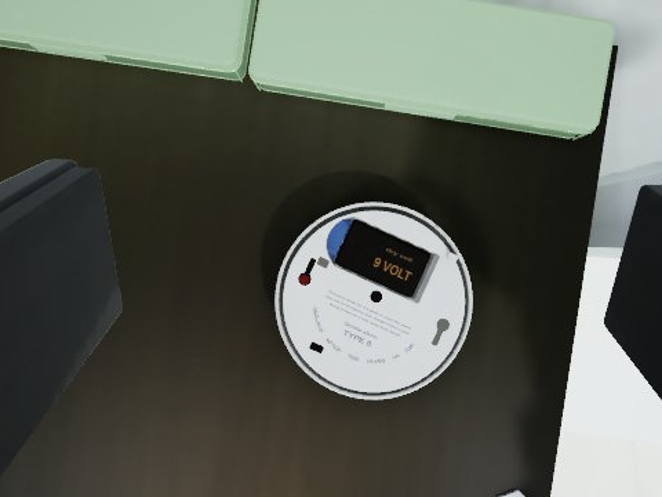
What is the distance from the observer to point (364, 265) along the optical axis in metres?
0.274

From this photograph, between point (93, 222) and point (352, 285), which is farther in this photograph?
point (352, 285)

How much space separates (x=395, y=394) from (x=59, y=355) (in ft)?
0.758

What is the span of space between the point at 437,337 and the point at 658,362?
210mm

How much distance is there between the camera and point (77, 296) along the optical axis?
68mm

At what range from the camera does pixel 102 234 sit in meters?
0.074

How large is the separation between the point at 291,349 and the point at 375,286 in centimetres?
5.5

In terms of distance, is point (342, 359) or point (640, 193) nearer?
point (640, 193)

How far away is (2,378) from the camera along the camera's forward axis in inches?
2.10

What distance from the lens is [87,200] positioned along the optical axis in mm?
70

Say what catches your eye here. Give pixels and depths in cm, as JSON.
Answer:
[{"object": "green plastic box", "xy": [368, 47], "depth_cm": 27.6}, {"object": "black battery", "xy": [381, 267], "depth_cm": 27.4}, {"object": "white smoke detector", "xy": [322, 330], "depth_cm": 27.4}]

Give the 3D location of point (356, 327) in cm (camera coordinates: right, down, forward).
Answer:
(1.3, 4.1, 27.4)

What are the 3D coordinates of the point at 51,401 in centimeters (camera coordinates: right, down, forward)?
(-3.2, 1.8, 6.2)

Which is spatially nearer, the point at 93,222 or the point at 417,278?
the point at 93,222

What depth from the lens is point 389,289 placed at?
0.940 ft

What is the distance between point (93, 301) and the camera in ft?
0.236

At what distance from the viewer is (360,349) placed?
27.4 cm
